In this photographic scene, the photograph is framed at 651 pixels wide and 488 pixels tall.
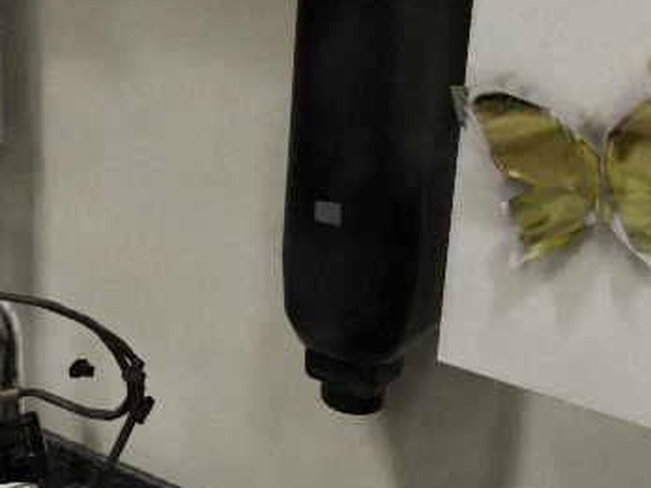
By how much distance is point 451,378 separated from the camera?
84.0cm

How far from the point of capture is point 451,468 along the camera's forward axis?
860mm

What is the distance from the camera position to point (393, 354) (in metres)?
0.76

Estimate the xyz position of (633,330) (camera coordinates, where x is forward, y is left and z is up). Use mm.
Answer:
(405, -99, -28)

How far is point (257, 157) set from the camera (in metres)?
0.88

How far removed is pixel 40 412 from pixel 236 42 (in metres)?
0.41

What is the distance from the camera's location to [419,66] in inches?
26.99

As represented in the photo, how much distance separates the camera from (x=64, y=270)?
1019 millimetres

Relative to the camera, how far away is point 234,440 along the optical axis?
0.97 meters

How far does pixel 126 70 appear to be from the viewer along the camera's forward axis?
3.033 feet

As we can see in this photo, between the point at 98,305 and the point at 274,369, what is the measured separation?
173mm

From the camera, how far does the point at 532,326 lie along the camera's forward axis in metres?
0.42

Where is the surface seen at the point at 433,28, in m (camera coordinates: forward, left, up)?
(0.684, -0.058, 0.116)

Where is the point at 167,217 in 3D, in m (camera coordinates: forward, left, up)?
(0.942, 0.118, 0.020)
